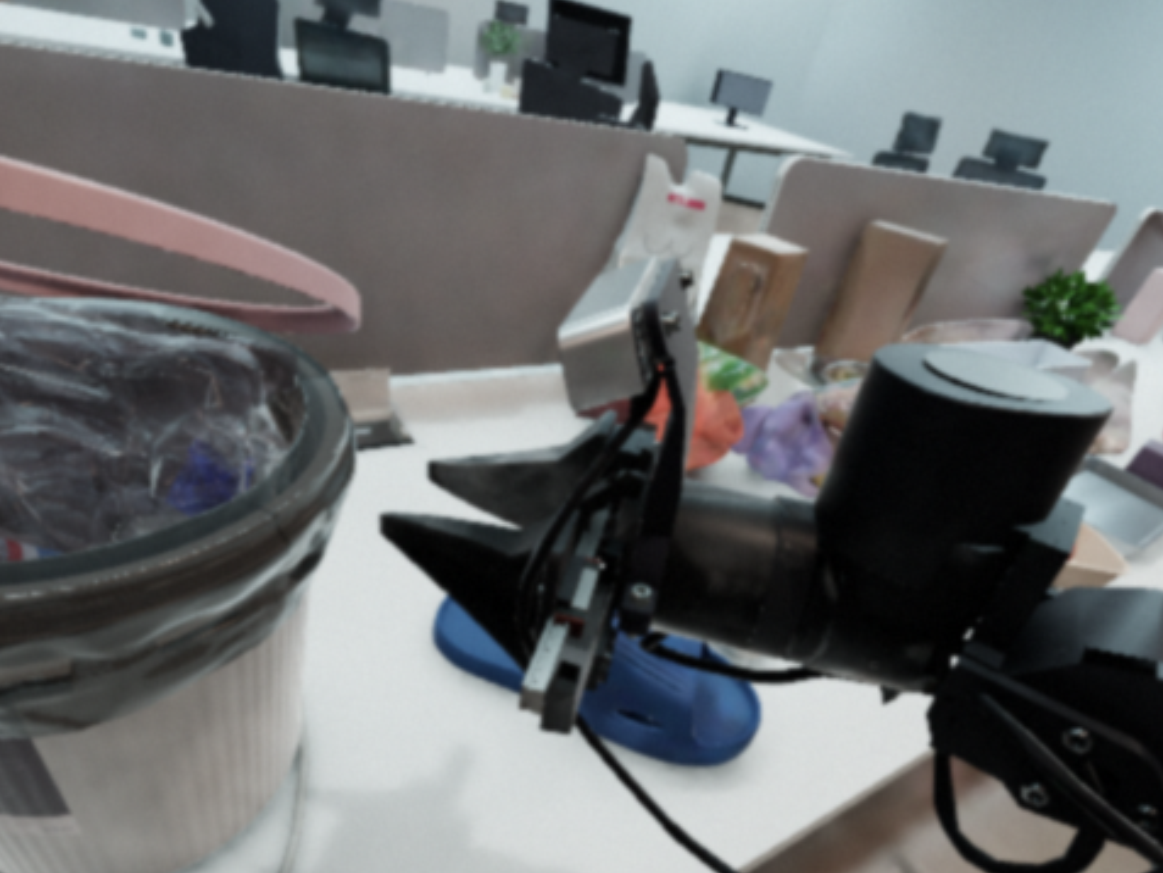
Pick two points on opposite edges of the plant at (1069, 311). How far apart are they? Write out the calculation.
Actual span ≈ 17.5 cm
Opposite edges: (1054, 273), (1081, 341)
Span in pixels = √((1081 − 1054)² + (341 − 273)²) = 73 px
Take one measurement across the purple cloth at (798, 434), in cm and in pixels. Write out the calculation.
Actual span ≈ 11.8 cm
Opposite edges: (778, 482), (814, 397)
Span in pixels = √((814 − 778)² + (482 − 397)²) = 92 px
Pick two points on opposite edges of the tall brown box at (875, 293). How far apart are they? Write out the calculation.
Actual span ≈ 13.7 cm
Opposite edges: (843, 280), (914, 310)
Span in pixels = √((914 − 843)² + (310 − 280)²) = 77 px
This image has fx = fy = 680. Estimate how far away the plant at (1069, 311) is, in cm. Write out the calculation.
Distance from the camera = focal length × actual span ÷ span in pixels = 680 × 17.5 ÷ 73 = 163.0 cm
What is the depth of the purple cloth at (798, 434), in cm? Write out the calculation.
Distance from the camera = focal length × actual span ÷ span in pixels = 680 × 11.8 ÷ 92 = 87.2 cm
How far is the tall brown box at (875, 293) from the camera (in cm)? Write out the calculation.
Distance from the camera = focal length × actual span ÷ span in pixels = 680 × 13.7 ÷ 77 = 121.0 cm
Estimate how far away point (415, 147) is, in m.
0.740
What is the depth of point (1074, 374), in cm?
140.6
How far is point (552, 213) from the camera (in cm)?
87.0
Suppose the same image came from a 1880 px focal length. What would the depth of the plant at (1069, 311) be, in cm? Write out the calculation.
Distance from the camera = focal length × actual span ÷ span in pixels = 1880 × 17.5 ÷ 73 = 450.7 cm
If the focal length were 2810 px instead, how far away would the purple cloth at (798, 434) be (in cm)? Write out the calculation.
Distance from the camera = focal length × actual span ÷ span in pixels = 2810 × 11.8 ÷ 92 = 360.4 cm
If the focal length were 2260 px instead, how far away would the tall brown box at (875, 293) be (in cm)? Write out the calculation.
Distance from the camera = focal length × actual span ÷ span in pixels = 2260 × 13.7 ÷ 77 = 402.1 cm
